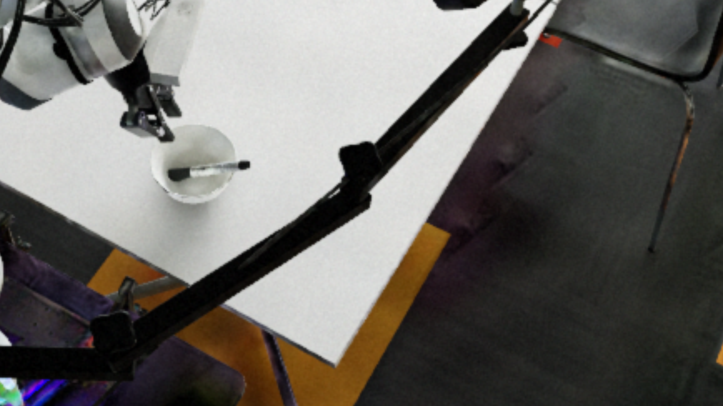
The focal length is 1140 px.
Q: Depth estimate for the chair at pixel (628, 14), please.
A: about 2.3 m
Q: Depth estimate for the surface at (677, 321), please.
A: about 2.5 m
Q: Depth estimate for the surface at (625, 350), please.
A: about 2.4 m
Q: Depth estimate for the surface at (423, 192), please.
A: about 1.7 m
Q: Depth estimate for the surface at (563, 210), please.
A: about 2.6 m
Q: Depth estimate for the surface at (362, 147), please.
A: about 0.9 m
